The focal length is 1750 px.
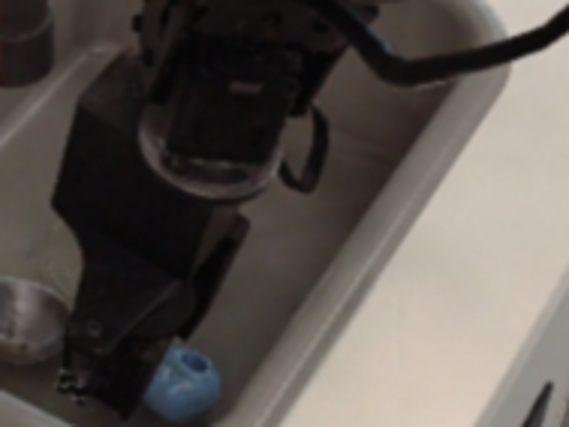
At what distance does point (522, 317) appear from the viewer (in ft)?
1.673

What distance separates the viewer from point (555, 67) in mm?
588

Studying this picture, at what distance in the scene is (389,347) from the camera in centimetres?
49.8

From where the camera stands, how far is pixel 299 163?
63.9 cm

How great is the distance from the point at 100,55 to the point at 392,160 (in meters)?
0.122

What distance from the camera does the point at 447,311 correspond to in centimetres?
50.9

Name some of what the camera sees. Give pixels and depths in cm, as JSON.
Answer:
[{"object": "blue handled utensil", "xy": [1, 323], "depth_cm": 57.0}]

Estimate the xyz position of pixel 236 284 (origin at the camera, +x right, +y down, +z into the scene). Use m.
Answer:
(-0.016, 0.024, 0.596)

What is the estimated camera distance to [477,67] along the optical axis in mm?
305

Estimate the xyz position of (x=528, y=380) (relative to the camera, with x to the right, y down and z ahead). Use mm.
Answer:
(84, 58, 613)

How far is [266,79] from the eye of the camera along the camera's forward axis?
0.439 m

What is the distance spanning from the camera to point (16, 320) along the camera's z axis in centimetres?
57.3

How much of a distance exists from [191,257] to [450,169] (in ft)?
0.336
